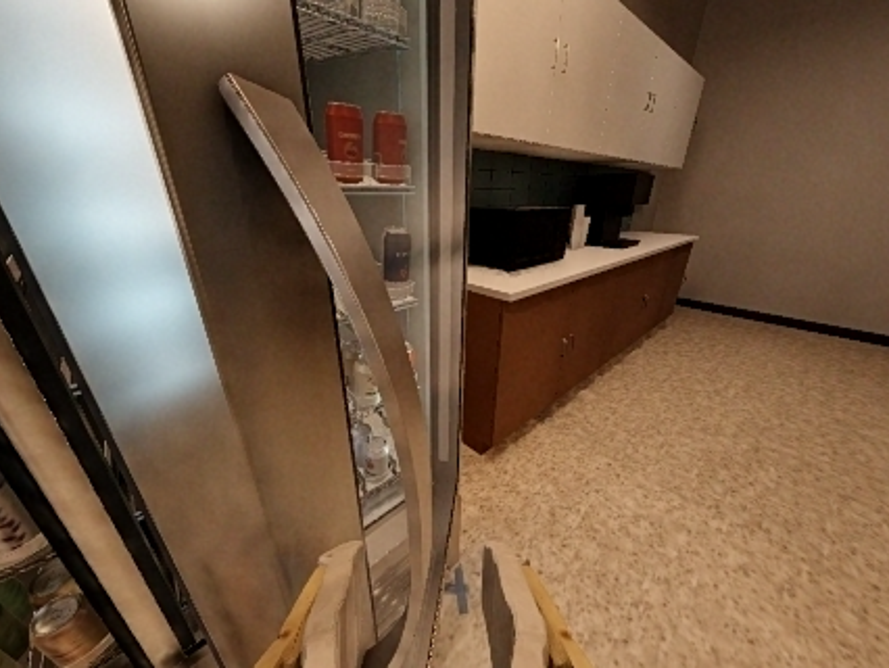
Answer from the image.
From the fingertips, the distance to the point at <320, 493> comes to five centimetres.
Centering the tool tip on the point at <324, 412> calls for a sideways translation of four centimetres to the left.
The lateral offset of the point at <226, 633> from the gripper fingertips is nine centimetres to the left.
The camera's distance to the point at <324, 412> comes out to fourteen centimetres.
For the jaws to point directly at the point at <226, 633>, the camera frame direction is down.
